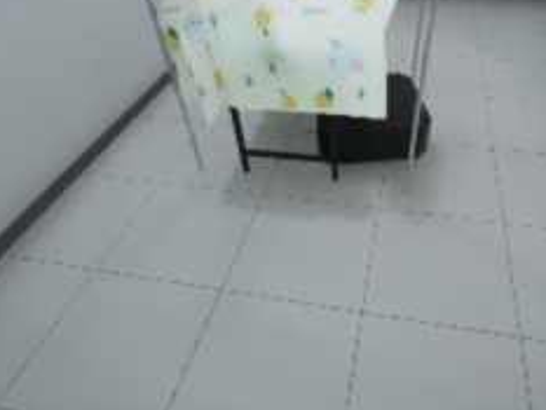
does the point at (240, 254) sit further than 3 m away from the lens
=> no
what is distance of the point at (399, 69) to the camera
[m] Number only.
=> 3.03
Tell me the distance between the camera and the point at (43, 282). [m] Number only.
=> 1.94
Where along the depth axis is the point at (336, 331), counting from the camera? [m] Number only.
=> 1.56
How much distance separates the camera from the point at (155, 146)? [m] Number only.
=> 2.62
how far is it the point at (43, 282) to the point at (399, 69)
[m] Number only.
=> 2.63
